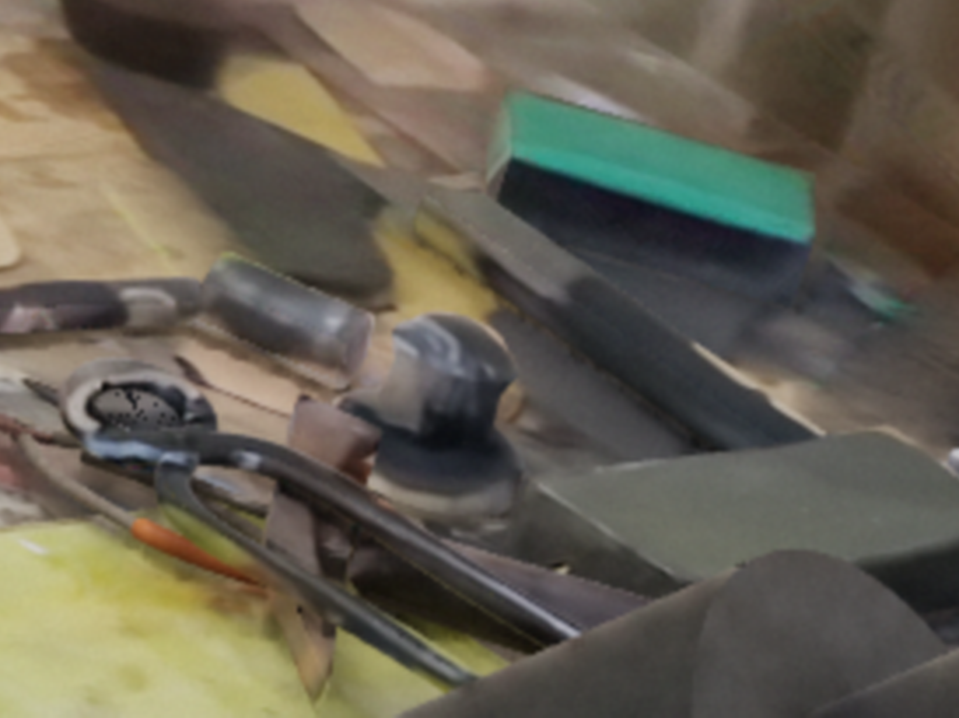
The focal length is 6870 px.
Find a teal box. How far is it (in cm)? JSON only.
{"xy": [740, 204], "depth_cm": 226.6}
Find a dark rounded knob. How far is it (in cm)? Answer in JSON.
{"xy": [456, 397], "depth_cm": 200.2}
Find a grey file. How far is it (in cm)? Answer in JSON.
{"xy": [505, 239], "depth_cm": 218.8}
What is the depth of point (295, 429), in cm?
193.1
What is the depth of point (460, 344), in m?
2.00
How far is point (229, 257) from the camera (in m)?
2.07
